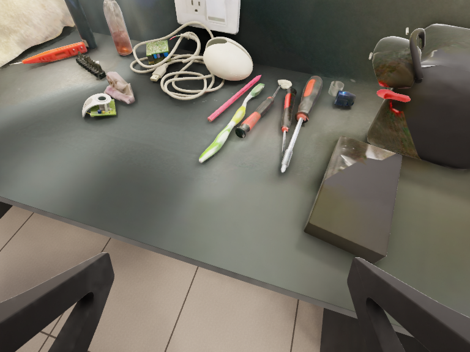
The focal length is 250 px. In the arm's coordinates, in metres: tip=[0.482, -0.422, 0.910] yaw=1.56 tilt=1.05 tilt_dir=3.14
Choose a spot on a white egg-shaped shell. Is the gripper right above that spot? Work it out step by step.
White egg-shaped shell: at (225, 59)
Where the gripper would land: (232, 341)
Offset right in the image ~ -0.021 m
Offset up in the image ~ 0.363 m
Image right, in the arm's axes = (cos(yaw), sin(yaw)) = (cos(1.56), sin(1.56)) = (0.011, 1.000)
Image up, in the arm's axes = (-sin(yaw), cos(yaw)) = (-1.000, 0.011)
Move = offset right * image right + offset up * image up = -0.021 * (0.011, 1.000) + 0.363 * (-1.000, 0.011) = (-0.363, -0.017) m
New position = tip + move = (0.482, -0.422) + (-0.363, -0.017) = (0.119, -0.439) m
Length of the move = sqrt((-0.363)**2 + (-0.017)**2) = 0.363 m
Lined up (within 0.02 m)? 0.363 >= 0.02, so no
